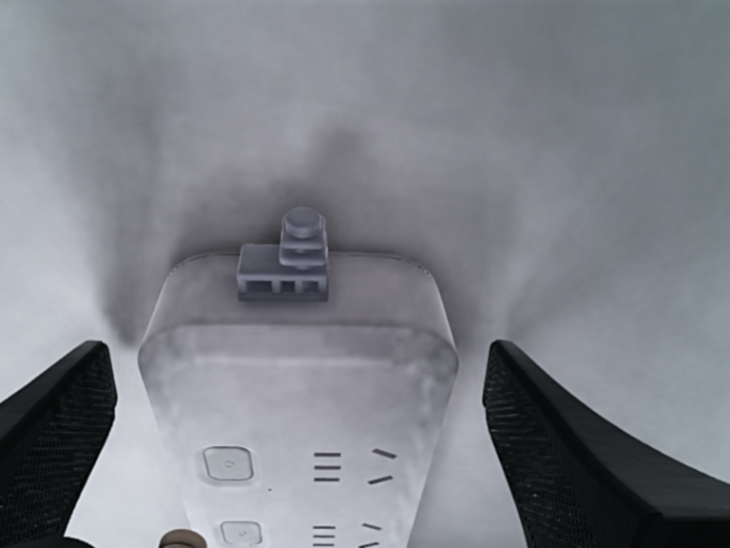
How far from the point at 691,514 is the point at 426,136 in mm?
76

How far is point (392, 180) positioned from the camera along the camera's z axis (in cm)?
12.0

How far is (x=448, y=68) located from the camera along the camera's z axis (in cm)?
10.4

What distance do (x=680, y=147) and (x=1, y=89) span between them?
0.441 feet

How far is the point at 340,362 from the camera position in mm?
115

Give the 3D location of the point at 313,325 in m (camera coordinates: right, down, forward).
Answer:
(-0.011, 0.010, 0.112)

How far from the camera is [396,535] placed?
17.4cm

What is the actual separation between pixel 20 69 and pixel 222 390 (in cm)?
7.4

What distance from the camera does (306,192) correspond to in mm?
121

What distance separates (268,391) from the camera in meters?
0.12

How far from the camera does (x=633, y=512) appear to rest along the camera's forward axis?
8.3 cm

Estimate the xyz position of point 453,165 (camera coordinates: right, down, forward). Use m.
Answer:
(0.018, -0.023, 0.119)

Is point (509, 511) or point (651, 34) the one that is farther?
point (509, 511)

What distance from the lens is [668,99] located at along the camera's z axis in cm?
11.2

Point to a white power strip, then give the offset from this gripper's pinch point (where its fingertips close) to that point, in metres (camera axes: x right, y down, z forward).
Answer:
(250, 380), offset (-0.007, -0.005, -0.030)

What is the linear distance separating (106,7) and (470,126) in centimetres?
7.0

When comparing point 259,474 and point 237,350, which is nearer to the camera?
point 237,350
